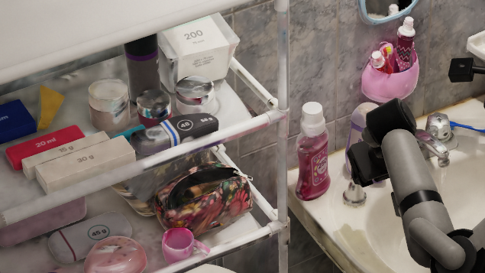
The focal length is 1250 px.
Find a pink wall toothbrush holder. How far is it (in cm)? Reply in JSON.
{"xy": [384, 89], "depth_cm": 223.8}
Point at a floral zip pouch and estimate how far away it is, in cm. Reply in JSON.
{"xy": [187, 214], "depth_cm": 190.4}
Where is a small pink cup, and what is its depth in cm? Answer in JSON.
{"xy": [182, 239], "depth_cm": 191.7}
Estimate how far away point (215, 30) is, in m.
1.869
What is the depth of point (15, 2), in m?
1.674
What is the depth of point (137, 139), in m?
1.751
